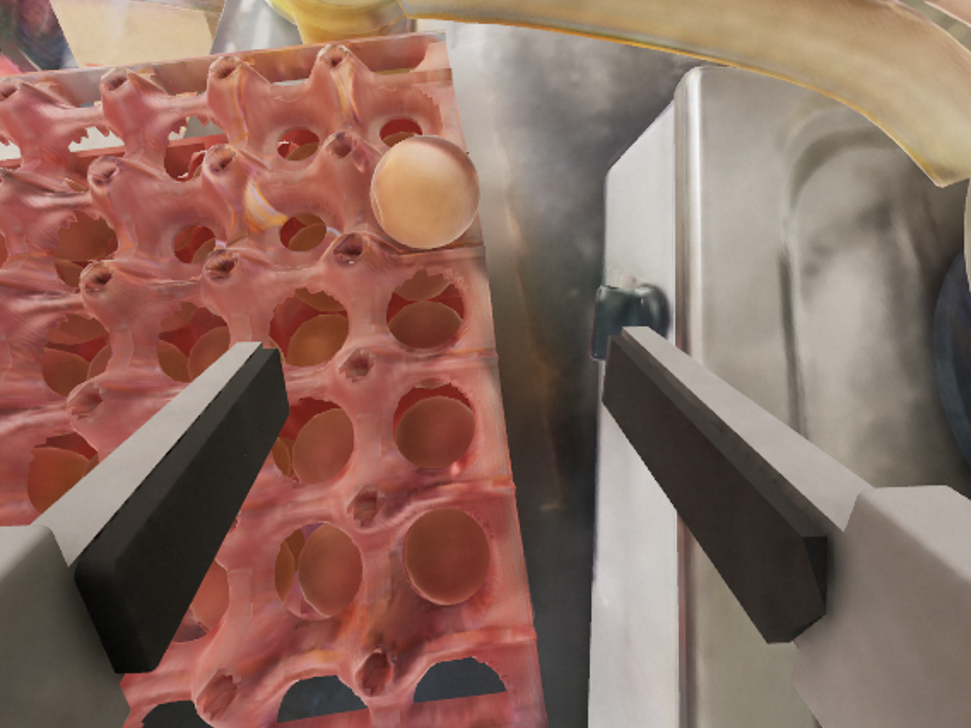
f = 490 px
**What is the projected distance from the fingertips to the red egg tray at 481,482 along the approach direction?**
73 mm

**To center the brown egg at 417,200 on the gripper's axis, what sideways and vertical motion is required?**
left: 6 mm / up: 17 mm

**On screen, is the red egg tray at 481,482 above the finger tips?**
no

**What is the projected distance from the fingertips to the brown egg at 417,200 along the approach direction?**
108 mm

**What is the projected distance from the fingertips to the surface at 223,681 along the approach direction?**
30 mm

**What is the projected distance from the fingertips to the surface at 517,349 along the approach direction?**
232 mm

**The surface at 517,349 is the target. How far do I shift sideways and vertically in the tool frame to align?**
right: 57 mm / down: 92 mm

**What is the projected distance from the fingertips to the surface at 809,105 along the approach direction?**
198 mm

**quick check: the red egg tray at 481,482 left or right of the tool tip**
right

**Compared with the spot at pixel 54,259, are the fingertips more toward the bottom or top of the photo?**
bottom

